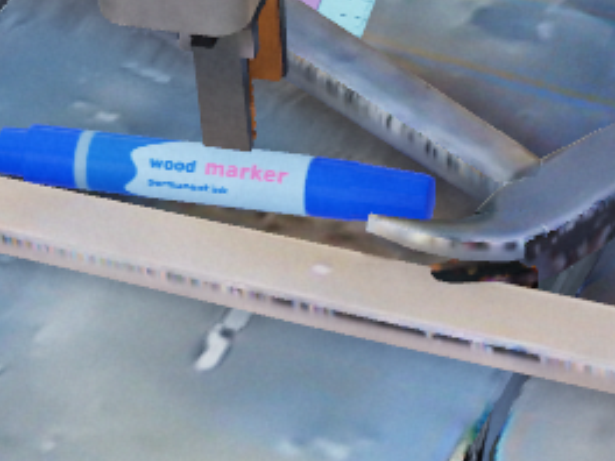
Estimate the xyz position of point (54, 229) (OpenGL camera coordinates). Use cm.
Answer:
(-7.9, 0.0, -160.5)

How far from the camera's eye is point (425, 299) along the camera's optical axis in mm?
1567

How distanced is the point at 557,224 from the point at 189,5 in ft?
0.479

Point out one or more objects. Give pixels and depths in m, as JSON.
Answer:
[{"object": "blue marker", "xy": [131, 157], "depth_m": 1.619}]

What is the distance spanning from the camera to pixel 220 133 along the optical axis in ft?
5.228

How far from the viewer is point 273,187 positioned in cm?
160.8

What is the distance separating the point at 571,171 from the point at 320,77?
0.316 feet

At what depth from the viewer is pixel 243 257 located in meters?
1.589

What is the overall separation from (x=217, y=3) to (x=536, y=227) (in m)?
0.136

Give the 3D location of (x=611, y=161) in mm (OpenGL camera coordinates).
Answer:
(95, 21, -1596)

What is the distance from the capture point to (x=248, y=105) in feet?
5.204

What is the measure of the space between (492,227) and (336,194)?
0.058 m

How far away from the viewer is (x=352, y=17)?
5.574 feet

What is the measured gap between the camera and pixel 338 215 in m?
1.607

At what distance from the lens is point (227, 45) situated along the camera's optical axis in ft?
5.143
